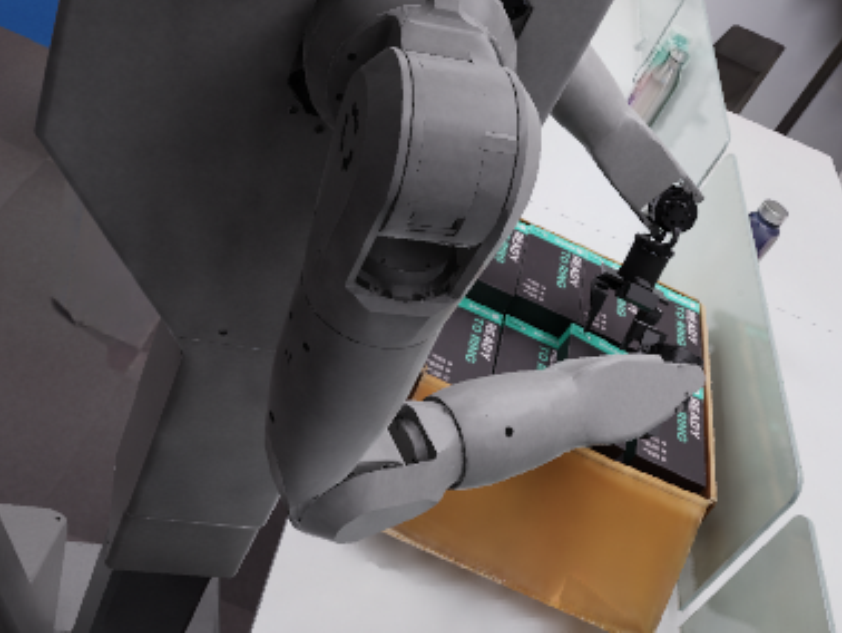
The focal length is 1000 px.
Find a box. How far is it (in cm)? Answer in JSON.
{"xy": [553, 295], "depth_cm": 156.0}
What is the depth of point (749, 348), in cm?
155.3
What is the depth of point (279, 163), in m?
0.798
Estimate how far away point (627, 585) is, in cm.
132.7
